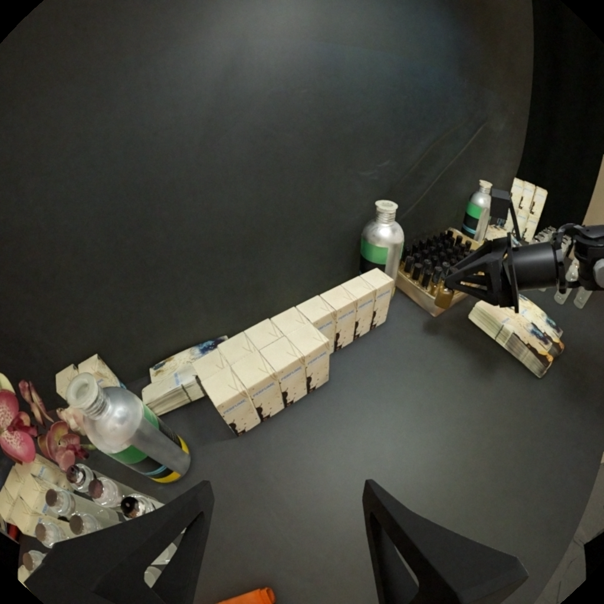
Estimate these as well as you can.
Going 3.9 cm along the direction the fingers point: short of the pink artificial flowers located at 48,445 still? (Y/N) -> Y
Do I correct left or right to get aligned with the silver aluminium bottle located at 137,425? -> Looks like left.
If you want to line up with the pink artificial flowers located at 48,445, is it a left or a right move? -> Left.
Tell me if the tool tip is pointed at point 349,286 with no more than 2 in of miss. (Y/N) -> N
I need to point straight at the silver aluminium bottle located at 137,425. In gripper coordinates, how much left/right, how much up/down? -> Move the gripper 0.142 m left and 0.042 m down.
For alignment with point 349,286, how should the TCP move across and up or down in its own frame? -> To line the gripper up with point 349,286 in its own frame, it should move 0.075 m right and 0.066 m up.
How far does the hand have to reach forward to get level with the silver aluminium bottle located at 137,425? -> Estimated 0.097 m.
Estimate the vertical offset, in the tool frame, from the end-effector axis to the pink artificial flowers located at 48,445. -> It's 0.110 m down.
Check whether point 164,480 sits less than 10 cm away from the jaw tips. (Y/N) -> N
